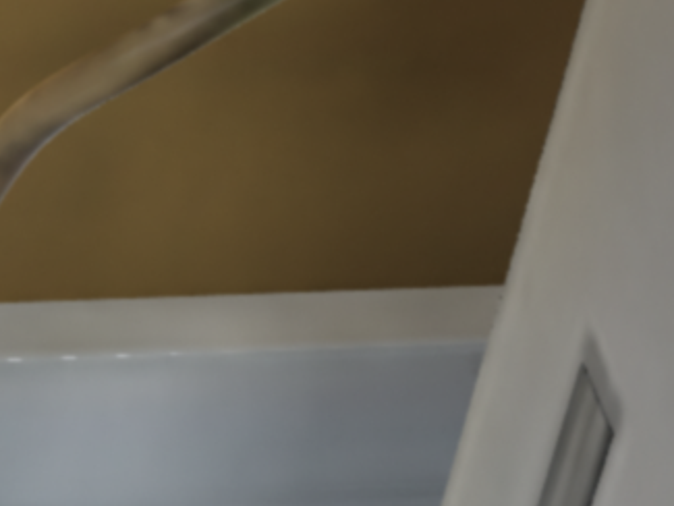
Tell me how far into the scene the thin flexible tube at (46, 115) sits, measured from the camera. ~1094mm
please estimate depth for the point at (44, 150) ~1200mm
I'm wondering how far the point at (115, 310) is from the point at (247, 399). ~32mm
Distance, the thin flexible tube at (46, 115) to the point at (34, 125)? ~5mm
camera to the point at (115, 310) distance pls ~1231mm
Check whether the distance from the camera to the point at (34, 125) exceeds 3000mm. nope
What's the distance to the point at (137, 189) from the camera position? ~1214mm
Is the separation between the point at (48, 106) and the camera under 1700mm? yep
